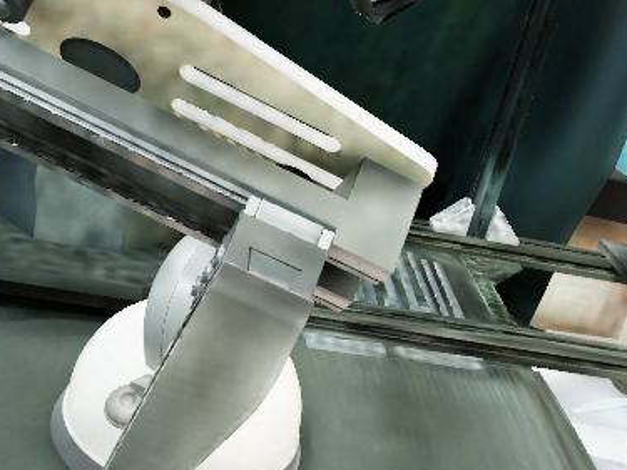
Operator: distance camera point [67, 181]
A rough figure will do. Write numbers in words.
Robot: Fifty-five centimetres
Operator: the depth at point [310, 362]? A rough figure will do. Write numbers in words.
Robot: Fifty-nine centimetres
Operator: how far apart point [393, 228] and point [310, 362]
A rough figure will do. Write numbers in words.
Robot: Forty centimetres
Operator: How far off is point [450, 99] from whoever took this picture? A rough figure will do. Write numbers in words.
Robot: Eighty centimetres
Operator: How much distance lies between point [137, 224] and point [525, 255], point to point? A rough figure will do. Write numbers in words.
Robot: Thirty-nine centimetres
